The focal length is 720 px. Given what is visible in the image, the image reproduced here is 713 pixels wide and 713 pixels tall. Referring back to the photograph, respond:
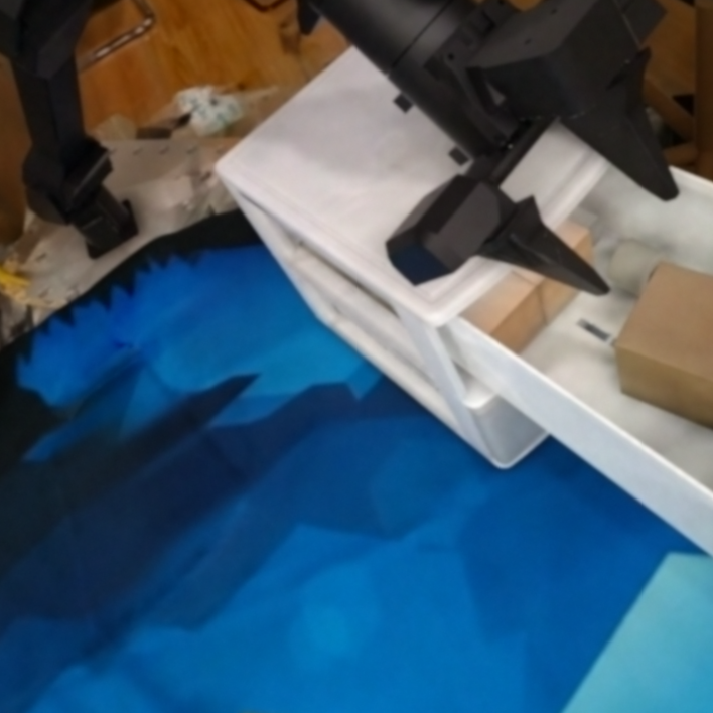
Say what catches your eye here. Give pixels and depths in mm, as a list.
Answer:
- brown cube (687, 363): 360 mm

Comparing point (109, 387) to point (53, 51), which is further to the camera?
point (109, 387)

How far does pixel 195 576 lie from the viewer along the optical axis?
0.58 metres

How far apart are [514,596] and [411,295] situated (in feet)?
0.74

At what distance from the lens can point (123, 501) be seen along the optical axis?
64.0 centimetres

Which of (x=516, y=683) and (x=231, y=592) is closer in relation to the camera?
(x=516, y=683)

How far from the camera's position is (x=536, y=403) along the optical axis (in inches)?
15.63

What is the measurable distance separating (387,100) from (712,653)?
0.40 metres

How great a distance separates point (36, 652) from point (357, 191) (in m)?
0.44

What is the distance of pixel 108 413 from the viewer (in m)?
0.70

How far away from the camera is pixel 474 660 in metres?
0.48

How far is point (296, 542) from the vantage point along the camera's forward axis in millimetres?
564

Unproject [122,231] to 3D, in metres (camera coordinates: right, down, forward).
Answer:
(-0.265, -0.144, 0.795)

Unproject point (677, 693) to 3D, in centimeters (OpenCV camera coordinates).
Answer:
(18.2, 18.9, 43.6)

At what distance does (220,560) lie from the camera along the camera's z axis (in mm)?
579

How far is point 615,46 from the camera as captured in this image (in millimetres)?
281

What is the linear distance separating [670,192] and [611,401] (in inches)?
4.84

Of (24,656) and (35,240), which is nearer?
(24,656)
